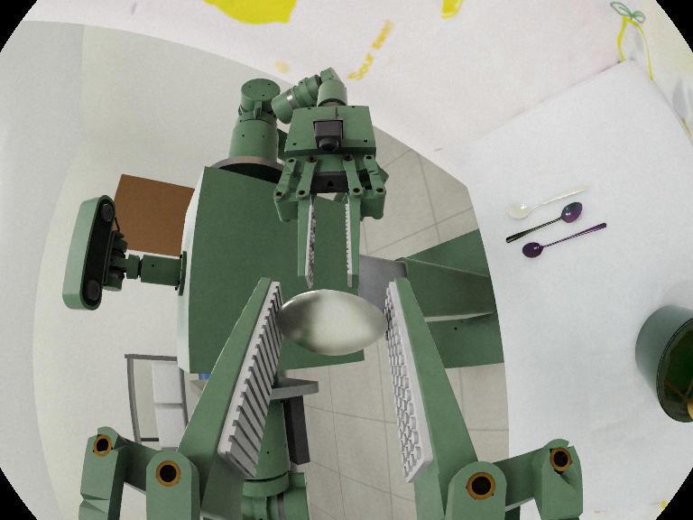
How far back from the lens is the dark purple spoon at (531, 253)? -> The dark purple spoon at (531, 253) sits about 51.4 cm away.
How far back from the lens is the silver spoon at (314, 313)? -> The silver spoon at (314, 313) sits about 8.3 cm away.
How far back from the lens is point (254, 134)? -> Point (254, 134) sits about 48.9 cm away.
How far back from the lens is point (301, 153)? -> Point (301, 153) sits about 26.1 cm away.
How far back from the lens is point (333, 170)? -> Point (333, 170) sits about 25.1 cm away.
